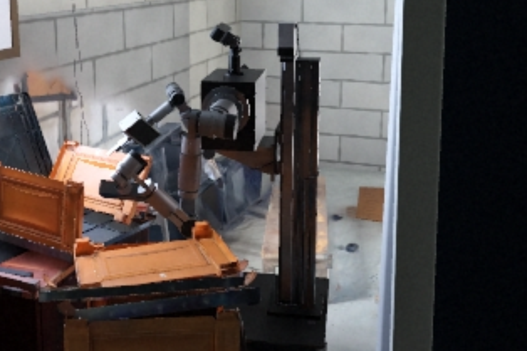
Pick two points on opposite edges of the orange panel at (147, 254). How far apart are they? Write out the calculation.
Actual span ≈ 39.6 cm
Opposite edges: (75, 263), (226, 246)
Span in the image = sqrt((226 - 75)^2 + (263 - 246)^2) = 152 px
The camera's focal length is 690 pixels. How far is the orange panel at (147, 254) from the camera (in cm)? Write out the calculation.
Depth = focal length * actual span / span in the image = 690 * 39.6 / 152 = 179.8 cm
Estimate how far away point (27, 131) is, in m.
2.660
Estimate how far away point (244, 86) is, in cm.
222.6
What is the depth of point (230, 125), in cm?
198.2
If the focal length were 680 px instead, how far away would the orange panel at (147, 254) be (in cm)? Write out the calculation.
Depth = focal length * actual span / span in the image = 680 * 39.6 / 152 = 177.2 cm
